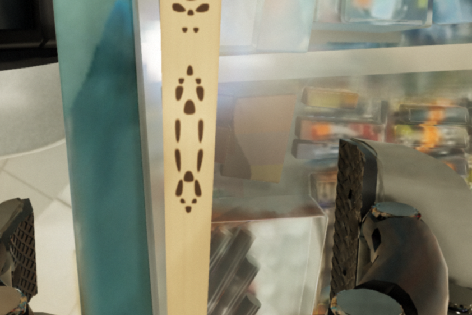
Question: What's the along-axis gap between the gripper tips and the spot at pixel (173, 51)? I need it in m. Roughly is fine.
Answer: 0.03m

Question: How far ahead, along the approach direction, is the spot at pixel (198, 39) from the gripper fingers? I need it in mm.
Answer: 30mm

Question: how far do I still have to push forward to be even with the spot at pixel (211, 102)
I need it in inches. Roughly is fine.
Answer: 1in

